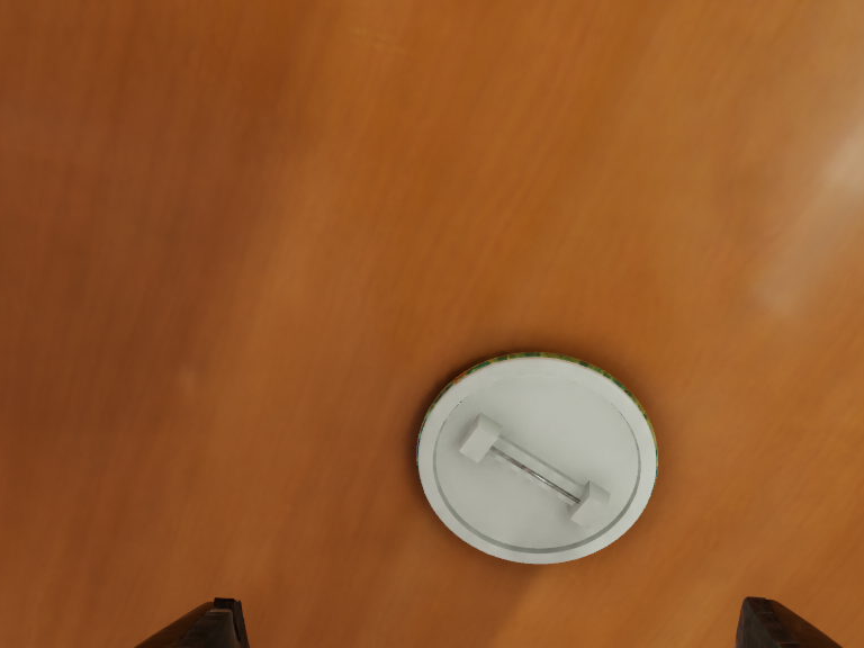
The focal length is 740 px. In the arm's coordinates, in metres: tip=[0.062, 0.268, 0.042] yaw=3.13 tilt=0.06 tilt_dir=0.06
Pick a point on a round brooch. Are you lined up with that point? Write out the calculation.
Round brooch: at (594, 449)
Spot straight below the gripper: (516, 470)
Offset right in the image ≈ 0.014 m
Offset up in the image ≈ 0.004 m
Image right, in the arm's axes = (cos(yaw), sin(yaw)) = (cos(3.13), sin(3.13)) = (-1.000, 0.012)
Image up, in the arm's axes = (-sin(yaw), cos(yaw)) = (-0.012, -1.000)
Move = offset right · image right + offset up · image up = 0.014 · (-1.000, 0.012) + 0.004 · (-0.012, -1.000) = (-0.014, -0.004) m
Target = tip + move = (0.062, 0.268) + (-0.014, -0.004) = (0.048, 0.264) m
Distance to move = √((-0.014)² + (-0.004)²) = 0.015 m
Lined up (within 0.02 m)? 0.015 < 0.02, so yes
